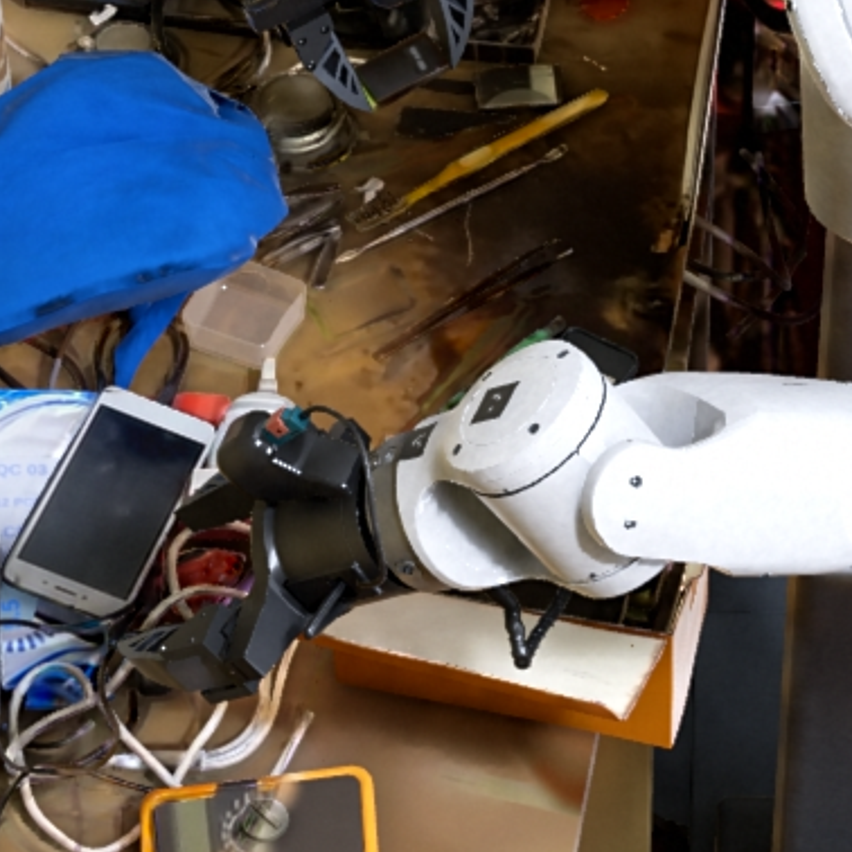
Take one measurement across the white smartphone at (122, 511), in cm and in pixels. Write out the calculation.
Actual size ≈ 7.5 cm
Endpoints: (50, 475), (166, 534)
Size in the image = √((166 − 50)² + (534 − 475)²) = 130 px
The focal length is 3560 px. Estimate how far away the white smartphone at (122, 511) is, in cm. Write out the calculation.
Depth = focal length × actual size / size in the image = 3560 × 7.5 / 130 = 205.4 cm
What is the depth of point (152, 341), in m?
2.10
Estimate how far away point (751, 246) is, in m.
2.91
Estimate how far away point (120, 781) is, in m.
1.90
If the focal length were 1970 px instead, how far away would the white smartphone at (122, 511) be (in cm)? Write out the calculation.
Depth = focal length × actual size / size in the image = 1970 × 7.5 / 130 = 113.7 cm
